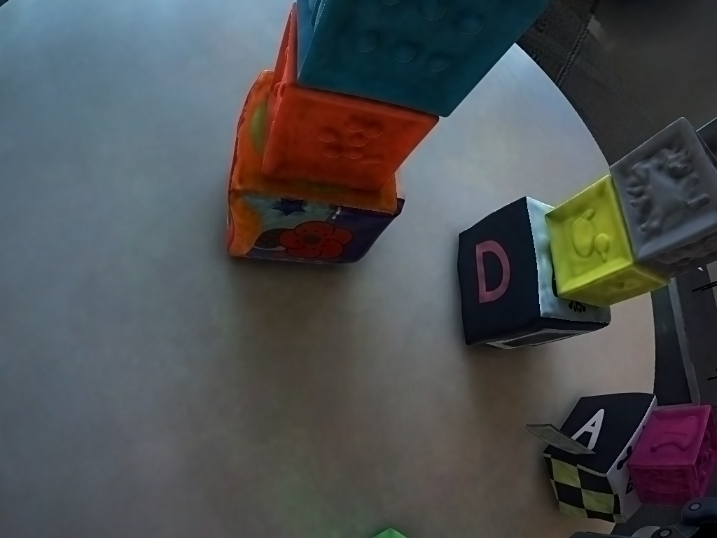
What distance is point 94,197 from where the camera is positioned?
0.595ft

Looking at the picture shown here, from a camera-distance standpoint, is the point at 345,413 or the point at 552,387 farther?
the point at 552,387

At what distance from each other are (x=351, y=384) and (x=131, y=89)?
265 millimetres

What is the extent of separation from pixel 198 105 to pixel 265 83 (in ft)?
0.343

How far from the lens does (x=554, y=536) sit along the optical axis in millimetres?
222

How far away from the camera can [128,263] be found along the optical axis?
0.590ft

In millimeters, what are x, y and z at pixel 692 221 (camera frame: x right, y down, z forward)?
(148, -21, 110)

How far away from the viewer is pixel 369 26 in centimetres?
8.1

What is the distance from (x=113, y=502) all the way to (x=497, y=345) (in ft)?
0.860

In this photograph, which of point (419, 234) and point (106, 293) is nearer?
point (106, 293)

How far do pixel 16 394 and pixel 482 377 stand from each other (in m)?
0.305

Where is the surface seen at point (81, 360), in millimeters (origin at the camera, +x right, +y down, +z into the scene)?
(-151, 50, 152)

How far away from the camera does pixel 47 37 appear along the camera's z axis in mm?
192

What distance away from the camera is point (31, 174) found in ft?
0.543

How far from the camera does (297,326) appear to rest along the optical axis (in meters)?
0.208

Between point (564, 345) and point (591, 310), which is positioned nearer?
point (591, 310)

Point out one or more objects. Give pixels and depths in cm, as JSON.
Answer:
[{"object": "grey block", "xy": [679, 191], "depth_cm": 11.6}, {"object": "orange block", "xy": [314, 129], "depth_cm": 12.2}, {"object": "pink block", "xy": [666, 454], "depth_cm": 15.6}]

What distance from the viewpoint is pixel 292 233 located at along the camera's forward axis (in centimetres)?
17.3
